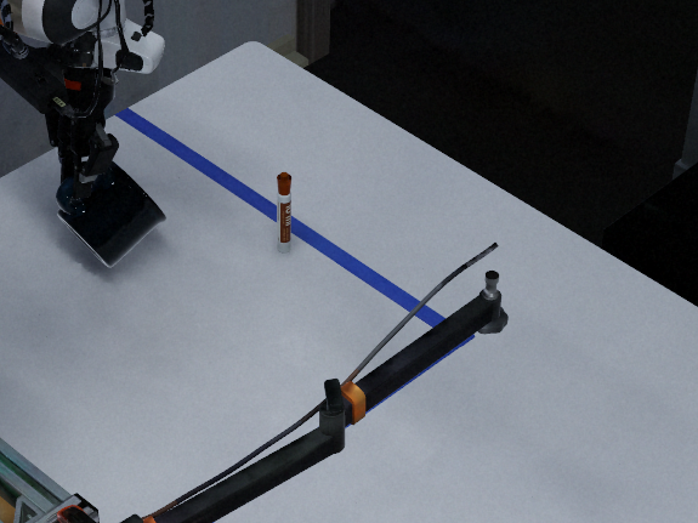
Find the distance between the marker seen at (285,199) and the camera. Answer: 7.9 feet
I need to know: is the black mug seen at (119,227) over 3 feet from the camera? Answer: yep
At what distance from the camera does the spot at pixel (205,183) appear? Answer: 8.4 feet
